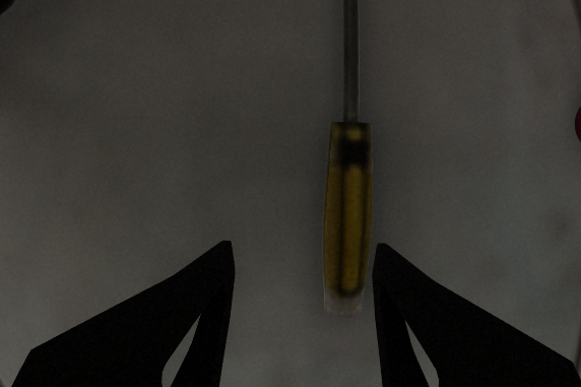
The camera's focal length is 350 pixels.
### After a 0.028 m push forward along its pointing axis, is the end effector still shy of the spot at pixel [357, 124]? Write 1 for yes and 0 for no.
1

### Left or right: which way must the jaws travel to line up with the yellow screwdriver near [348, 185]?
Confirmed: right.

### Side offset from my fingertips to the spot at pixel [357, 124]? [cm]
My estimate is 2 cm to the right.

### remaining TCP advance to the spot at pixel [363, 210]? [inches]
Something like 1 in.

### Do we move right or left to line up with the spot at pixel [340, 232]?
That's right.

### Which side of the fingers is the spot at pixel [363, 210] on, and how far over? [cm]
Something like 2 cm to the right.

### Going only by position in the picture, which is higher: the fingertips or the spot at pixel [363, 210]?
The spot at pixel [363, 210] is higher in the picture.

